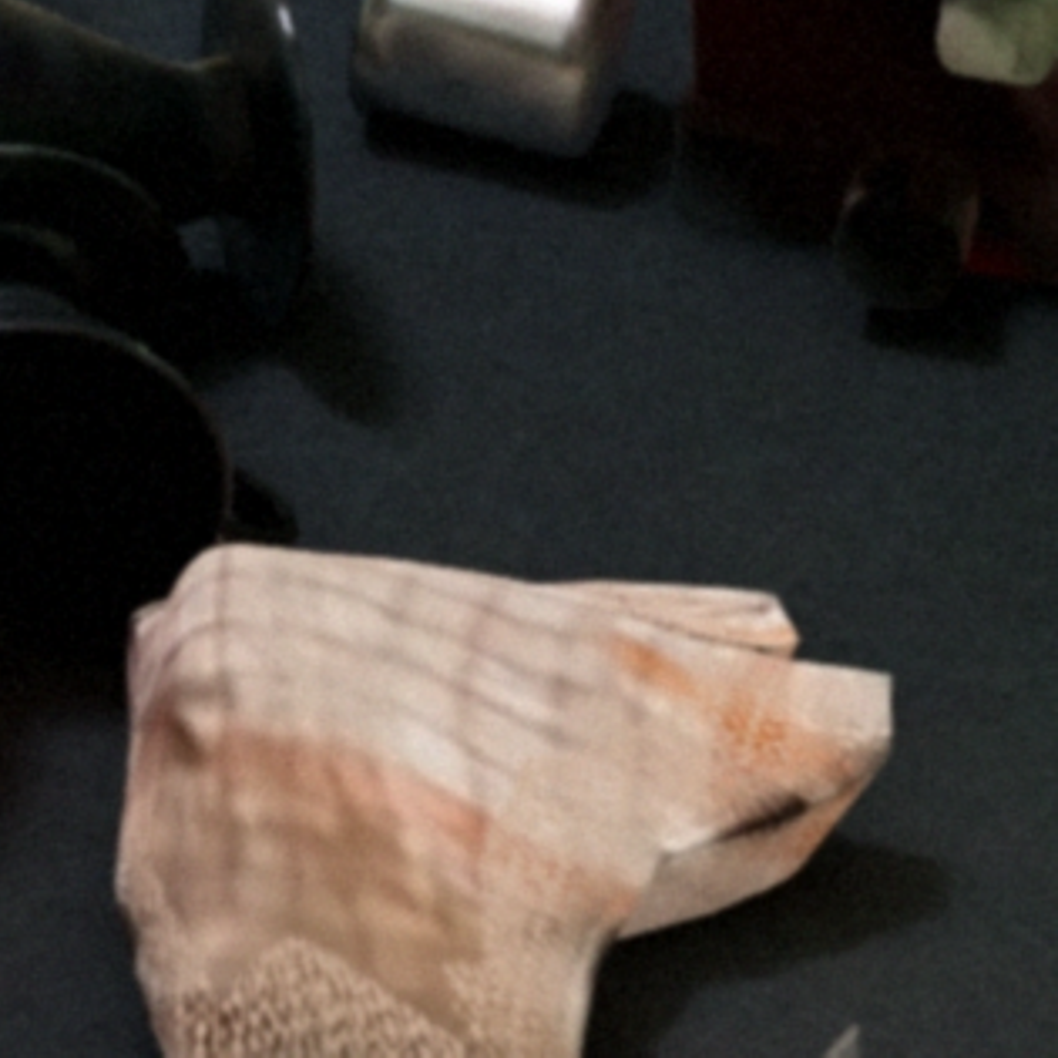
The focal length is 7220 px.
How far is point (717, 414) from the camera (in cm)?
163.6
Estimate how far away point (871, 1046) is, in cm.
146.7
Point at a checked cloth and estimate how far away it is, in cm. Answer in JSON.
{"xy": [384, 878], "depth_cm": 144.6}
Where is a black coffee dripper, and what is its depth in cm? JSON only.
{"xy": [203, 142], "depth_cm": 162.8}
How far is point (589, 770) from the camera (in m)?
1.48
